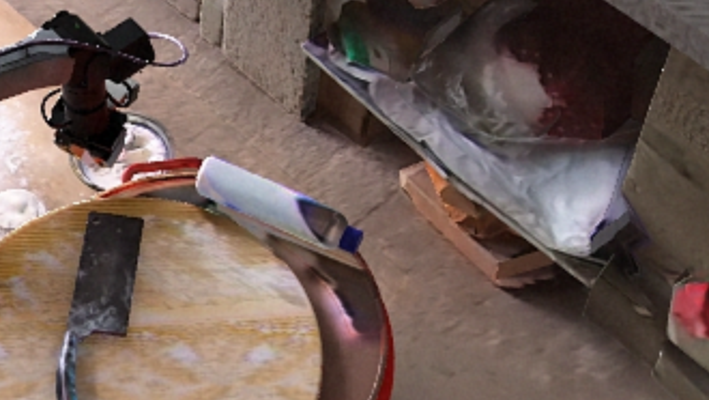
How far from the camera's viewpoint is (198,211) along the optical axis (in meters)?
2.240

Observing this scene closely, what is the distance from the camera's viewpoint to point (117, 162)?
2554 mm

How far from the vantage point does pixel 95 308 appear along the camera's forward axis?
2.138 meters

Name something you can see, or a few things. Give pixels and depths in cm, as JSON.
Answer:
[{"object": "clear plastic bag", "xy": [478, 65], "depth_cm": 271.6}, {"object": "white cylinder", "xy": [256, 205], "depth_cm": 222.6}, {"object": "white plastic bag", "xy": [570, 207], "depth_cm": 266.1}, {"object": "black cleaver", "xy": [87, 317], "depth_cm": 212.9}, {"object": "round lid", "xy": [224, 336], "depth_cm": 213.8}]

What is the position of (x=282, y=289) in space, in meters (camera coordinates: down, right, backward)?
(0.107, -0.087, -2.184)

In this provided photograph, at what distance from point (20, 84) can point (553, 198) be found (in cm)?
85.0

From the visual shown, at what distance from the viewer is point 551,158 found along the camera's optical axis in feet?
8.879

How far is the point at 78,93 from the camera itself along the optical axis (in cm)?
234.0

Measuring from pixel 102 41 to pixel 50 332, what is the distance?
15.38 inches

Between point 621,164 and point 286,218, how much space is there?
66.1 centimetres

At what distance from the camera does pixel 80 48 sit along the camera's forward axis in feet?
7.403

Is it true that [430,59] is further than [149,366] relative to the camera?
Yes

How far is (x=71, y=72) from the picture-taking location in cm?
226.8

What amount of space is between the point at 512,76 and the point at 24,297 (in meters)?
0.888

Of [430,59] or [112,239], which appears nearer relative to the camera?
[112,239]

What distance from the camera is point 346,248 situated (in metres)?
2.218

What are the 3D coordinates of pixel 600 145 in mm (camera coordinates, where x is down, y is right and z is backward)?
(-82, 366, -2693)
